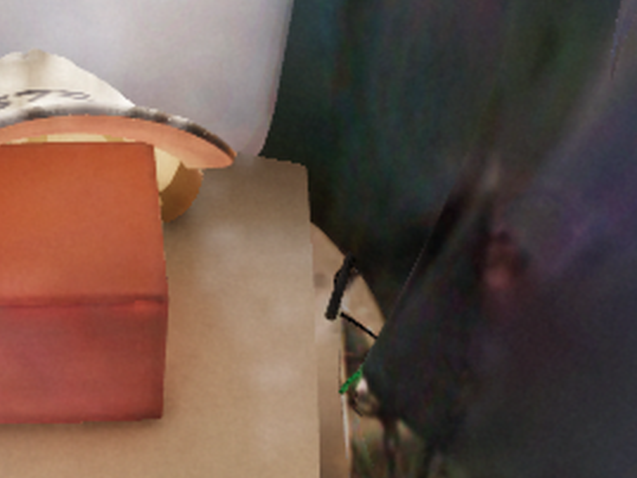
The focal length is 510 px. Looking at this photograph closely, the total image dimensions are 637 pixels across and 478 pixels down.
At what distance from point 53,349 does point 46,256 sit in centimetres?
3.7

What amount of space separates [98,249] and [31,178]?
5.7 centimetres

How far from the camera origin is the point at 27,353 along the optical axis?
0.174 m

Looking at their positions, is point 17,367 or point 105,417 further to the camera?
point 105,417

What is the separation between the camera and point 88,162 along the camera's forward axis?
22.0cm

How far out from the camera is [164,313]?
18.0cm

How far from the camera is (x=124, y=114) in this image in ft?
0.467

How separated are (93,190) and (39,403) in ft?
0.340

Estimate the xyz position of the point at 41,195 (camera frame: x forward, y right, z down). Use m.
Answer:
(0.196, -0.119, -0.020)

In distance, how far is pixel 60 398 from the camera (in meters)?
0.203

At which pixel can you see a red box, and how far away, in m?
[34, 225], 0.183 m

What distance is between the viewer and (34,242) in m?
0.177

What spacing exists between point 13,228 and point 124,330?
0.207ft

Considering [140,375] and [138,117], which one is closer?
[138,117]

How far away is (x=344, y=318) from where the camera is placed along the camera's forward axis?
1.161 metres

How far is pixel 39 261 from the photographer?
171 millimetres

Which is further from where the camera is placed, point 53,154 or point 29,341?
point 53,154

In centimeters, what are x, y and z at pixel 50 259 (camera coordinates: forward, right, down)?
(17.3, -10.1, 0.8)
